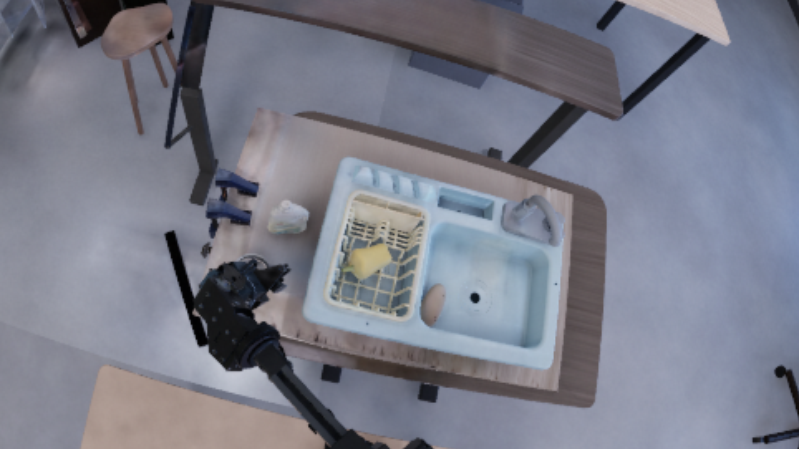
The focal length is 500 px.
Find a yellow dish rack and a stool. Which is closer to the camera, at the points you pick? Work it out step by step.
Yellow dish rack: pixel (362, 201), depth ≈ 77.4 cm
Stool: pixel (135, 22), depth ≈ 118.4 cm
Compare the depths: 77.4 < 118.4
Answer: yellow dish rack
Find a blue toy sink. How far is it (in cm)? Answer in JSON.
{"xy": [511, 317], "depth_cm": 80.9}
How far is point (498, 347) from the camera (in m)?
0.73
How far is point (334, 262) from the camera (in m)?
0.71
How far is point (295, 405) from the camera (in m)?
0.42
